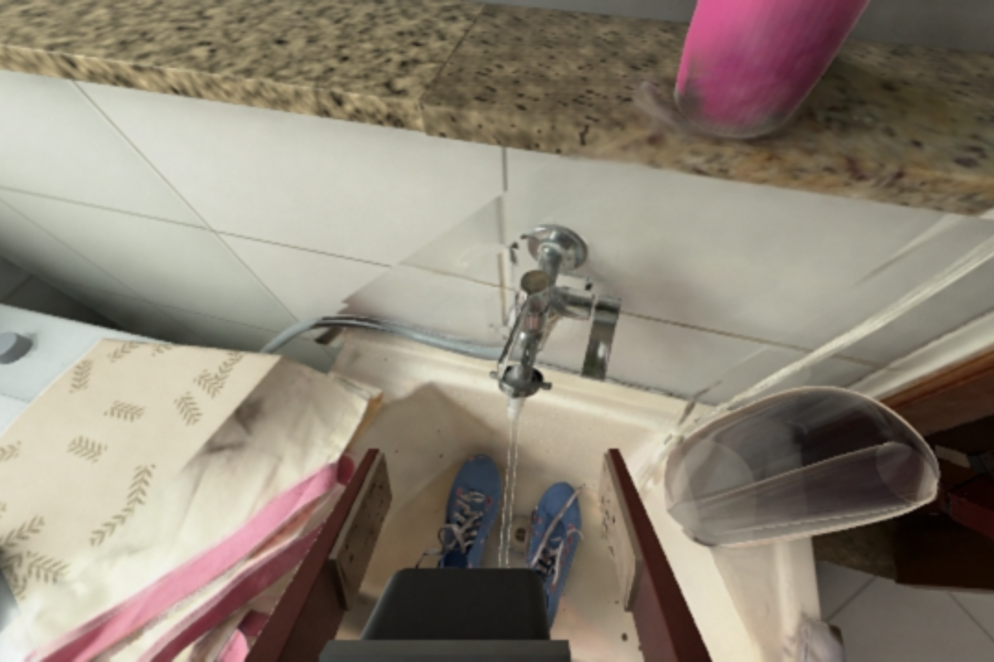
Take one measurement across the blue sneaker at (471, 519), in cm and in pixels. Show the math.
True size ≈ 7.8 cm
Edges: (445, 508), (491, 528)
Size in the image = sqrt((491 - 445)^2 + (528 - 508)^2) = 50 px
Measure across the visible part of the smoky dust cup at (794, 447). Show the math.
True size ≈ 10.2 cm
Edges: (783, 392), (812, 535)
Size in the image = sqrt((812 - 783)^2 + (535 - 392)^2) = 146 px
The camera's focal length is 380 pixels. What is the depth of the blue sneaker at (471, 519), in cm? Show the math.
Depth = focal length * true size / size in the image = 380 * 7.8 / 50 = 59.3 cm
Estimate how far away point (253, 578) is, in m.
0.36
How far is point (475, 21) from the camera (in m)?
0.27
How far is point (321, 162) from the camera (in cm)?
29.8
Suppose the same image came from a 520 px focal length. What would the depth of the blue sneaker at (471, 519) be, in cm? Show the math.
Depth = focal length * true size / size in the image = 520 * 7.8 / 50 = 81.1 cm
